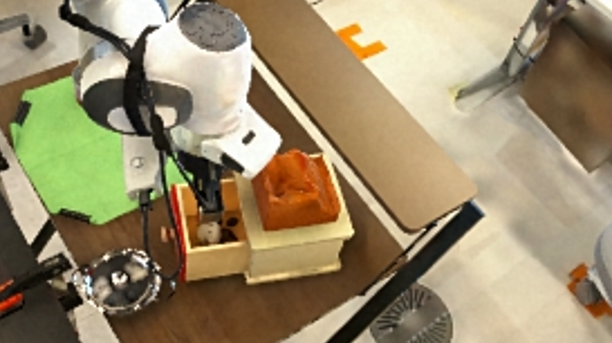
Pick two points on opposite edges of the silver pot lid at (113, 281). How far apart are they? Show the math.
Actual size ≈ 9.8 cm
Endpoints: (83, 281), (154, 281)
Size in pixels = 154 - 83 = 71 px
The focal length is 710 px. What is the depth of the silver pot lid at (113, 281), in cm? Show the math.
Distance = focal length * actual size / size in pixels = 710 * 9.8 / 71 = 98.0 cm
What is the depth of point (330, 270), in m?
1.09
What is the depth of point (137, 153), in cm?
81.3
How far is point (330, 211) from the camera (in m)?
0.99
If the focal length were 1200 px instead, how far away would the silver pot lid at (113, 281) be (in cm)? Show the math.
Distance = focal length * actual size / size in pixels = 1200 * 9.8 / 71 = 165.6 cm
